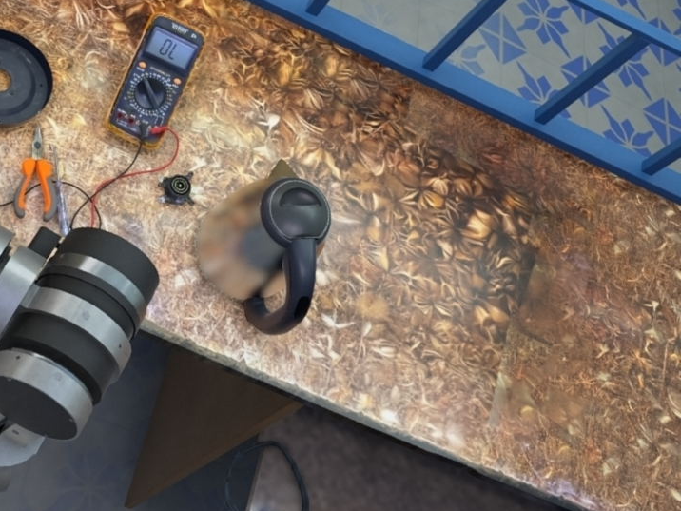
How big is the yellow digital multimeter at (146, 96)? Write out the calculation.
Physical span ≈ 18.8 cm
Edges: (127, 139), (182, 21)
Span in pixels = sqrt((182 - 127)^2 + (139 - 21)^2) = 130 px
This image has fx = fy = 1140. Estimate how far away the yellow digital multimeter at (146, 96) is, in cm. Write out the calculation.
Distance from the camera = focal length * physical span / span in pixels = 1140 * 18.8 / 130 = 164.9 cm
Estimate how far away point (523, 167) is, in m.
1.916
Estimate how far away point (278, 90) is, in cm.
180.2
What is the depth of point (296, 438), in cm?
190.0
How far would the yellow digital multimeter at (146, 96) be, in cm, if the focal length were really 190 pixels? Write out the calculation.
Distance from the camera = focal length * physical span / span in pixels = 190 * 18.8 / 130 = 27.5 cm
